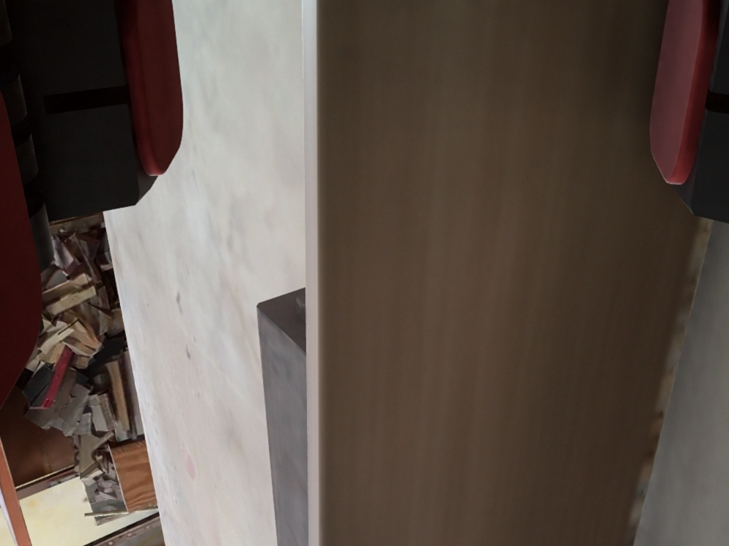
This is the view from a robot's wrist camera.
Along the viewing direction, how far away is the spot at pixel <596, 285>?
19.3 centimetres
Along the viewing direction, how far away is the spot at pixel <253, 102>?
42.1 centimetres
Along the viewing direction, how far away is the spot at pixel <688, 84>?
12.9 centimetres
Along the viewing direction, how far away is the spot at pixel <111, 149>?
13.2 centimetres
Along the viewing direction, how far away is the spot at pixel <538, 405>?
20.7 centimetres
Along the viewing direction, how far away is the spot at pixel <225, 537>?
72.6 centimetres
